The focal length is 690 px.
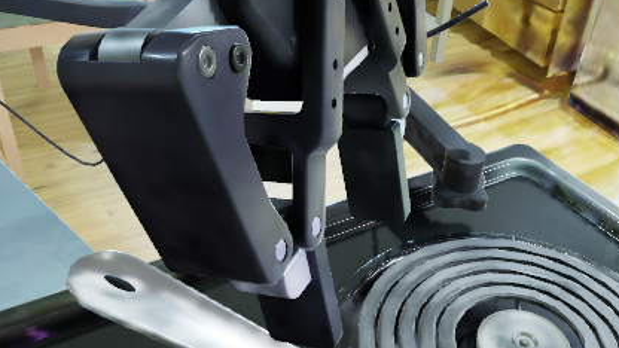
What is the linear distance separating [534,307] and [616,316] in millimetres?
67

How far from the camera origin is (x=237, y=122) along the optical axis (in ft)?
0.445

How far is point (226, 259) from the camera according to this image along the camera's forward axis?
14.9 centimetres

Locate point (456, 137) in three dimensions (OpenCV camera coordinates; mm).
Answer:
(104, -26, 487)

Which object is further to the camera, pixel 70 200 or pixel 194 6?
pixel 70 200

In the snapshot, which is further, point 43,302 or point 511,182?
point 511,182

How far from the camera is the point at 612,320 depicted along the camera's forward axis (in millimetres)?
396

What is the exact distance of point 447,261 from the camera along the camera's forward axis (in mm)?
437

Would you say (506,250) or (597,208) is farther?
(597,208)

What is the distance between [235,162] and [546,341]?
0.305 m

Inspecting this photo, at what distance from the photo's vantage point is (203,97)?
0.125 meters

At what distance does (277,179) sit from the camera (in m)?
0.179

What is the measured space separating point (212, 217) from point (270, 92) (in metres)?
0.042

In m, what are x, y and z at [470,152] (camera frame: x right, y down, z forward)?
(0.112, -0.015, 0.473)

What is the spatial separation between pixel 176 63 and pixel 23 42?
1.926 meters

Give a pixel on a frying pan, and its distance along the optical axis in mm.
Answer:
[125, 281], 273 mm

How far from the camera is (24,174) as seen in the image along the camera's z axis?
2014 mm

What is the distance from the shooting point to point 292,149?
6.49 inches
